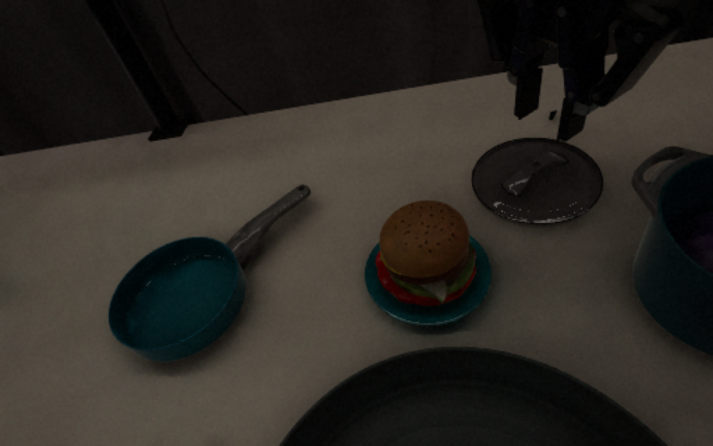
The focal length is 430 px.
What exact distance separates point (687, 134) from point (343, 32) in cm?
81.6

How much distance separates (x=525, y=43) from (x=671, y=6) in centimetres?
94.2

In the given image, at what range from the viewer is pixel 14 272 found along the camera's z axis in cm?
46.6

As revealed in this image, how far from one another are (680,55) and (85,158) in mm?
743

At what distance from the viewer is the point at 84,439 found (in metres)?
0.33

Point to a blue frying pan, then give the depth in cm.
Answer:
[152,319], 37.9 cm

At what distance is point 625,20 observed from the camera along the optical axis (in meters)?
0.24

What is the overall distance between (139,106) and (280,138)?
0.88 meters

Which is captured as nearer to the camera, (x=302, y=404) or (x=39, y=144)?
(x=302, y=404)

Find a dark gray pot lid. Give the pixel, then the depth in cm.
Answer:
[520, 169], 39.5 cm

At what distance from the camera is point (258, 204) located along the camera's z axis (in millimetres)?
457

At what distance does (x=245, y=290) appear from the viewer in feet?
1.25

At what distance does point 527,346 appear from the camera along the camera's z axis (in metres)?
0.30

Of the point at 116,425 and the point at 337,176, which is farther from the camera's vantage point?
the point at 337,176

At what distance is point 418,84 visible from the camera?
1123 mm

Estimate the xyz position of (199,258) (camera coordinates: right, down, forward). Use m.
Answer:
(-0.153, 0.035, 0.419)

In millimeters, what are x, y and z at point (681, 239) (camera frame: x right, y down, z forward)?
(213, 10, 281)

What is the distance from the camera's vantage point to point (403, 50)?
41.37 inches

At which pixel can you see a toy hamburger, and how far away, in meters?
(426,243), 0.297 meters

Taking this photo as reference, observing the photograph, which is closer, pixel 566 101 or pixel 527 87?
pixel 566 101

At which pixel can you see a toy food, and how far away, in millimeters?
(458,280), 315 millimeters
